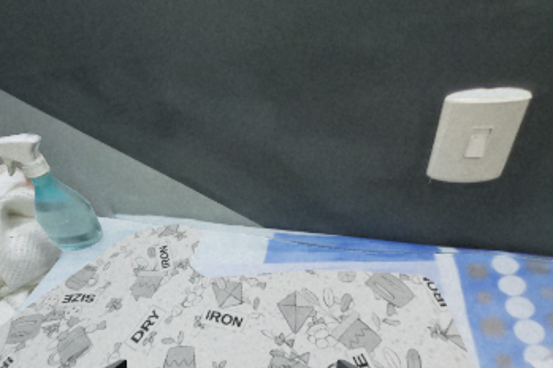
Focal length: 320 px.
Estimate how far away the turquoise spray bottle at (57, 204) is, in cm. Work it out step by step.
True span: about 14.6 cm
Opposite edges: (38, 179), (89, 247)
Apparent span = sqrt((89 - 38)^2 + (247 - 179)^2) = 85 px
Distance = focal length * true span / apparent span = 320 * 14.6 / 85 = 55.0 cm
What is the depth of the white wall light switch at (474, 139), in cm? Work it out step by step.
True span: about 7.5 cm
Opposite edges: (443, 131), (510, 149)
Apparent span = sqrt((510 - 443)^2 + (149 - 131)^2) = 69 px
Distance = focal length * true span / apparent span = 320 * 7.5 / 69 = 34.8 cm
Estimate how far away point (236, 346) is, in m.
0.40
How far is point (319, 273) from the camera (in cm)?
46.3
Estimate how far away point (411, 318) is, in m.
0.40
